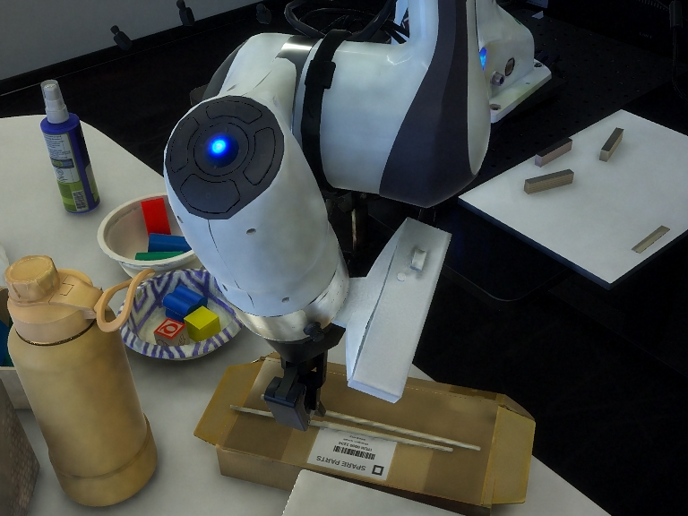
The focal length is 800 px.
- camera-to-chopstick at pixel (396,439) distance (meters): 0.751
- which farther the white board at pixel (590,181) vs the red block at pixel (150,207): red block
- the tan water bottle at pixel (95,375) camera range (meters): 0.663
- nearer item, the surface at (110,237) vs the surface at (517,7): surface at (110,237)
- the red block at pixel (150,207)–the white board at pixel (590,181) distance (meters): 0.547
